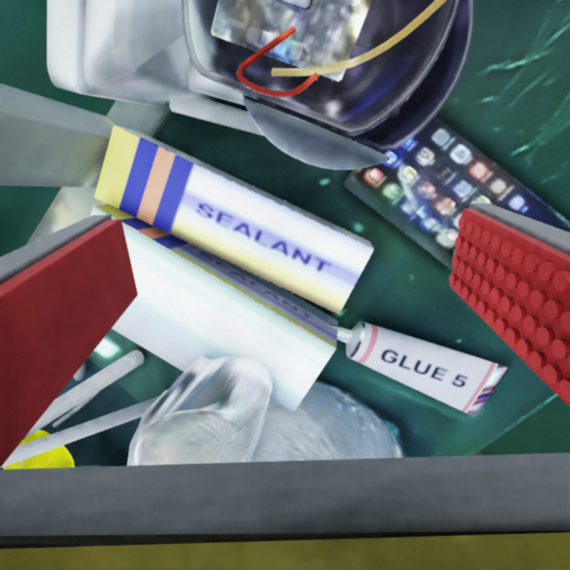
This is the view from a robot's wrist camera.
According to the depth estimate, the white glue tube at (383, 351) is 300 millimetres from the camera.
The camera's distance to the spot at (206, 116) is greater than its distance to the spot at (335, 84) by 98 millimetres.
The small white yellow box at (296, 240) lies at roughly 278 millimetres from the camera.
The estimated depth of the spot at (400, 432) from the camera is 346 millimetres.
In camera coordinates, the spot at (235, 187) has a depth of 274 millimetres.
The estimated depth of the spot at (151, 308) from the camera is 289 millimetres.
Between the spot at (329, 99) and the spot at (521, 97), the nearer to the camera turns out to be the spot at (329, 99).
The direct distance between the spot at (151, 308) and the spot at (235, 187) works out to 115 millimetres.
